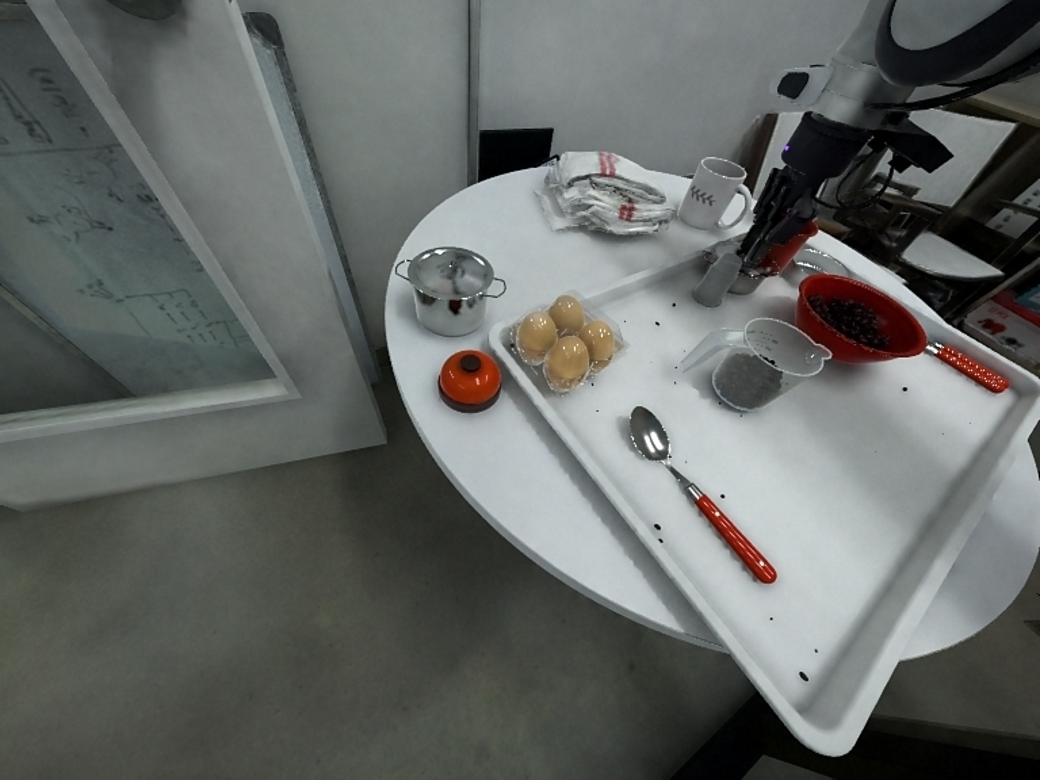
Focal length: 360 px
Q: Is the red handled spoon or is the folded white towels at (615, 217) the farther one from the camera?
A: folded white towels
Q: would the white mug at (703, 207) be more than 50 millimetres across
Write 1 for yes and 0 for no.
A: 1
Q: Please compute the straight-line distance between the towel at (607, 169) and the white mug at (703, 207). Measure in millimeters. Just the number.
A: 203
